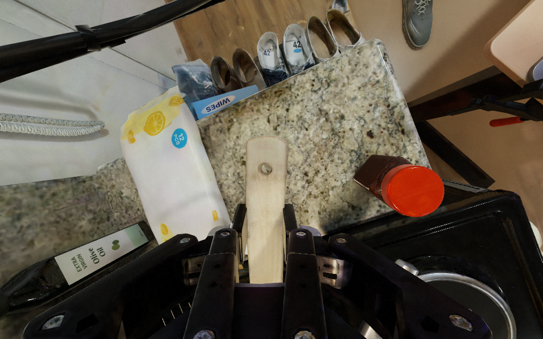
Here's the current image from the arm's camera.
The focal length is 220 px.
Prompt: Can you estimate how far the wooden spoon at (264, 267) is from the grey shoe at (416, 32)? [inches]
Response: 52.3

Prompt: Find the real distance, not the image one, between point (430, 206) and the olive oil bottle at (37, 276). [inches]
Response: 18.3

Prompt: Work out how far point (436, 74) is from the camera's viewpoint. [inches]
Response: 43.1

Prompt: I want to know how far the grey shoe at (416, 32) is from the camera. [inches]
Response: 41.1

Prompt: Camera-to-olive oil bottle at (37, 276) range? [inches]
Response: 10.7

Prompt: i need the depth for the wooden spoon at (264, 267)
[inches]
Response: 6.2

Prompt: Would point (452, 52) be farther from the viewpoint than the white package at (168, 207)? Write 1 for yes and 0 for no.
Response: 1

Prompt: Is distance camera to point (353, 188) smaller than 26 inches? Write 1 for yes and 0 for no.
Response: 1

